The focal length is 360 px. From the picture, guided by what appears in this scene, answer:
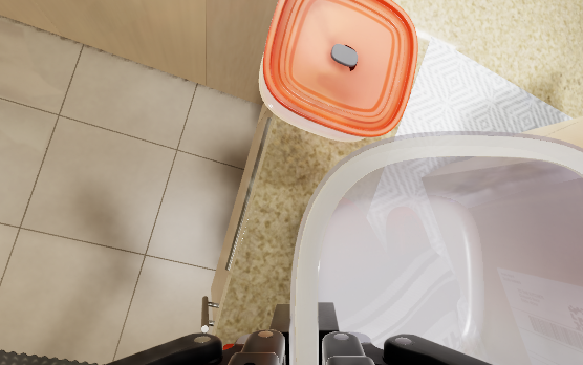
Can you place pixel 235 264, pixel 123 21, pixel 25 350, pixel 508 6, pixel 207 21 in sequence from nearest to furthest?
1. pixel 235 264
2. pixel 508 6
3. pixel 207 21
4. pixel 123 21
5. pixel 25 350

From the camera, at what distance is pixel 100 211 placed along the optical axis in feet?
3.739

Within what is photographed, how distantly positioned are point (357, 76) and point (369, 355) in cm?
32.2

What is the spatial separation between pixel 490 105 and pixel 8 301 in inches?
51.44

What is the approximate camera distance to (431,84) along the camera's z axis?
1.519ft

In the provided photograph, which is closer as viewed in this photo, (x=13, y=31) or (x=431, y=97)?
(x=431, y=97)

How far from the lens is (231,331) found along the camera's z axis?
385 millimetres

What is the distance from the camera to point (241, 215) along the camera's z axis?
0.471 meters

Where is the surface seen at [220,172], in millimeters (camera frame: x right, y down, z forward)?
(-235, -32, 1231)

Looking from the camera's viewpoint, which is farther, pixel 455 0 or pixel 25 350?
pixel 25 350

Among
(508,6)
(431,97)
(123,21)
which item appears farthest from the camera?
(123,21)

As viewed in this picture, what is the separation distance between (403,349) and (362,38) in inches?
13.93

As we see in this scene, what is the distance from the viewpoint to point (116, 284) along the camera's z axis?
1133 millimetres

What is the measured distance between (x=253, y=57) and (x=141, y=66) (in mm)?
520

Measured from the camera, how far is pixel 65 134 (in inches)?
44.73

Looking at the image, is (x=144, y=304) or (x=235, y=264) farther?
(x=144, y=304)

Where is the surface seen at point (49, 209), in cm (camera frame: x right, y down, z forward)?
(-71.7, 8.1, 111.0)

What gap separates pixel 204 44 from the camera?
87.5 centimetres

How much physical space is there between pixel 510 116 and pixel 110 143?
109.6cm

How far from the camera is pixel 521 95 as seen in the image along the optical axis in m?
0.496

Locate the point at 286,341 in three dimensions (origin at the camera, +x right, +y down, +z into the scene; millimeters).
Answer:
(-1, 54, 120)

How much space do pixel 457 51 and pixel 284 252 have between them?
34.7cm

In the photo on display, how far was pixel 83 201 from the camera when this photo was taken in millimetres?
1131
